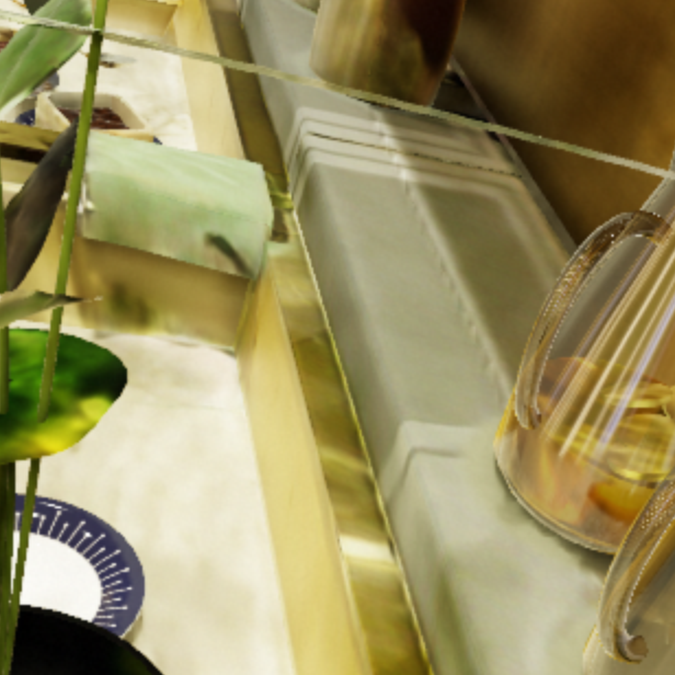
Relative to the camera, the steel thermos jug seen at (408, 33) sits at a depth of 42.4 in.
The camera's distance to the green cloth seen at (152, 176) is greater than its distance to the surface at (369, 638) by 13.3 in.
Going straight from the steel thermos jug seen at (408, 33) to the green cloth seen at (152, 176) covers 11.2 in.
